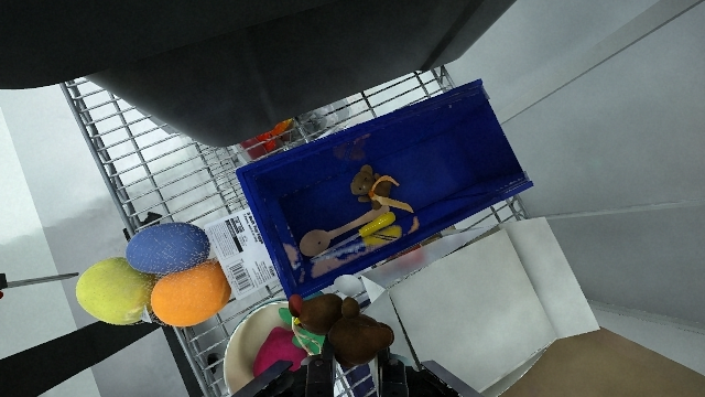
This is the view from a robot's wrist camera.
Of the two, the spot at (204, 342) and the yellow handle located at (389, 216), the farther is the spot at (204, 342).
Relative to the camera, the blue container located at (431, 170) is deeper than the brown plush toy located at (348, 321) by 10 inches.
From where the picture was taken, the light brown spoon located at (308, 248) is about 14 inches away.
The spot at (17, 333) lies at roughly 36 inches from the camera.
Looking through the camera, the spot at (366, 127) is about 11 inches away.
